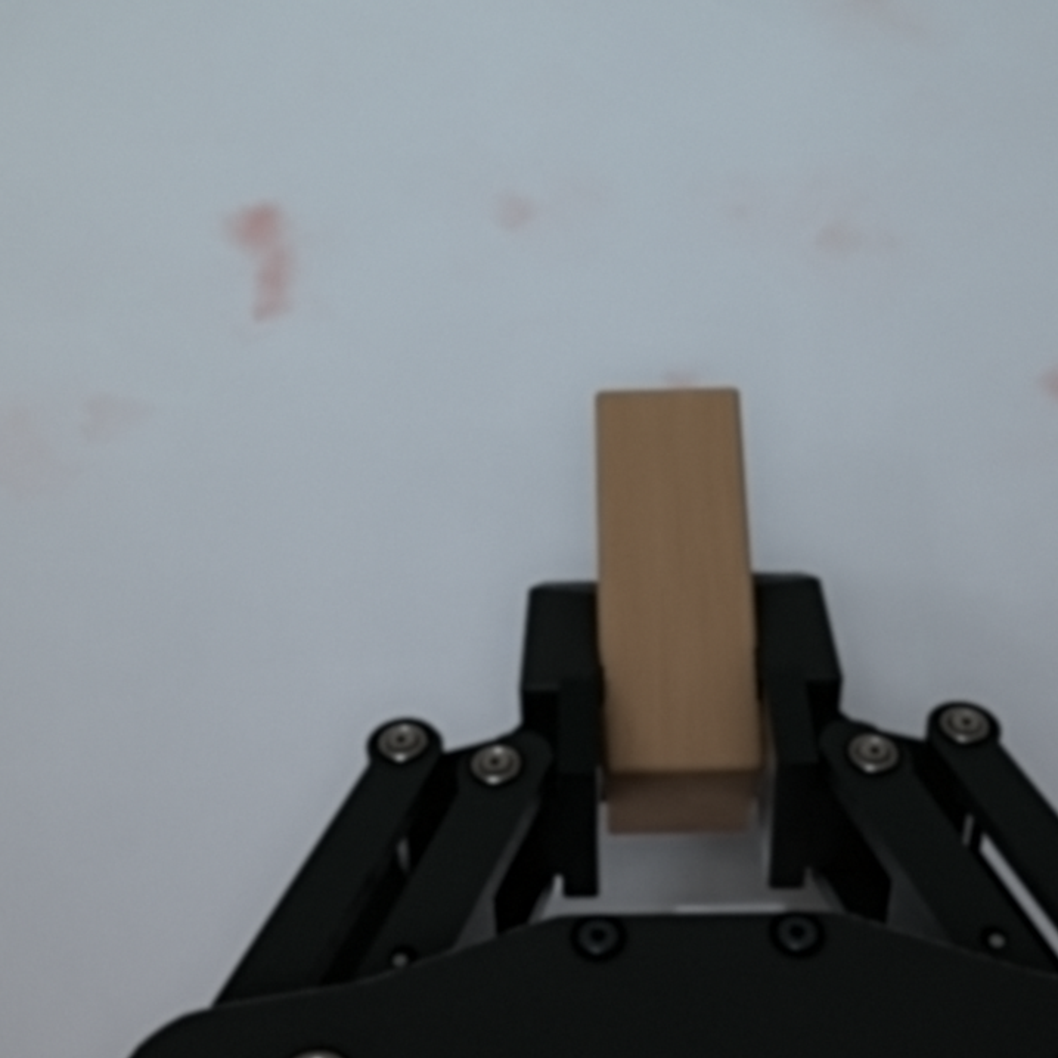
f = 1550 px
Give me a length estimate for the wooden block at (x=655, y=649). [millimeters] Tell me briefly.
At its longest, the wooden block at (x=655, y=649) measures roughly 51 mm.
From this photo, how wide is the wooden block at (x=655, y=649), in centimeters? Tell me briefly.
To fit around the wooden block at (x=655, y=649), the fingers should spread 1.7 cm.
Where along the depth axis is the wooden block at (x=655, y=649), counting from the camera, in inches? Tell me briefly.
The range from the camera to the wooden block at (x=655, y=649) is 6.5 in.
